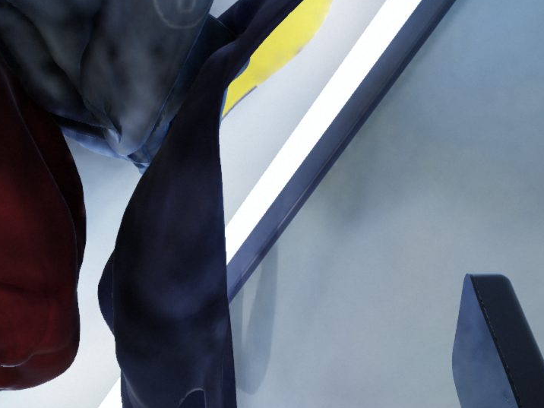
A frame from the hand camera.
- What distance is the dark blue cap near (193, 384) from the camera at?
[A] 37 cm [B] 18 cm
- A
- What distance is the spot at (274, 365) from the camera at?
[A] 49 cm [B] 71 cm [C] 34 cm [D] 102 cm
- A
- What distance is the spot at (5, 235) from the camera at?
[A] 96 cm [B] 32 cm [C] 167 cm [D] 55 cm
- B
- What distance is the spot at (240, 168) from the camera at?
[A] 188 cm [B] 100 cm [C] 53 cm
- C
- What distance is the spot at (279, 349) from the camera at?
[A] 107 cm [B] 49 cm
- B
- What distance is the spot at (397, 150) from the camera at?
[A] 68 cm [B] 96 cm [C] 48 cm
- C
